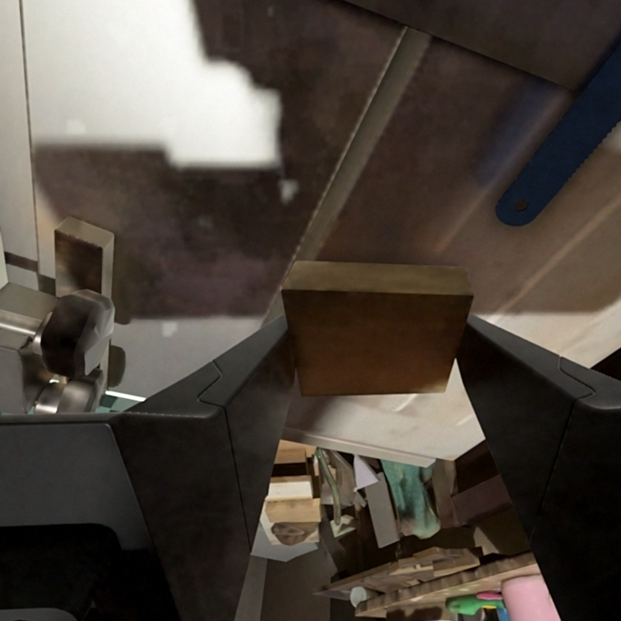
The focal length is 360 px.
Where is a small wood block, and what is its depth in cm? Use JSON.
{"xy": [324, 302], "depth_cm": 8.7}
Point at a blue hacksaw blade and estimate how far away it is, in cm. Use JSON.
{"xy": [595, 103], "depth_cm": 8.5}
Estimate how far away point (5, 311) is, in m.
0.11
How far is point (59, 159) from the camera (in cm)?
10.1
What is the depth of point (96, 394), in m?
0.14
